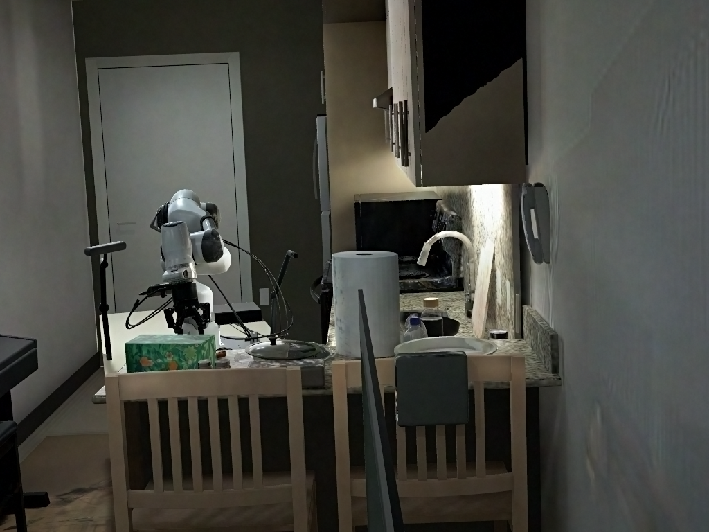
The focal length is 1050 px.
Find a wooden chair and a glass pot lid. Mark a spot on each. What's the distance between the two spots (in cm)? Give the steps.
Wooden chair: at (499, 503), depth ≈ 268.6 cm
Glass pot lid: at (289, 350), depth ≈ 277.1 cm
Difference across the image ≈ 66.4 cm
Depth difference = 277.1 − 268.6 = 8.5 cm
Straight-line distance = √(difference across the image² + depth difference²) = √(66.4² + 8.5²) = 66.9 cm
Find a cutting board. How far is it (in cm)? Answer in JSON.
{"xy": [487, 262], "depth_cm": 365.0}
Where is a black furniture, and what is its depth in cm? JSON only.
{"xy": [7, 427], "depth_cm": 411.3}
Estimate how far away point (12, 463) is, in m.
4.18
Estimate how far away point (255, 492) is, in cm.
254.1
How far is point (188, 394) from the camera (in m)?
2.50
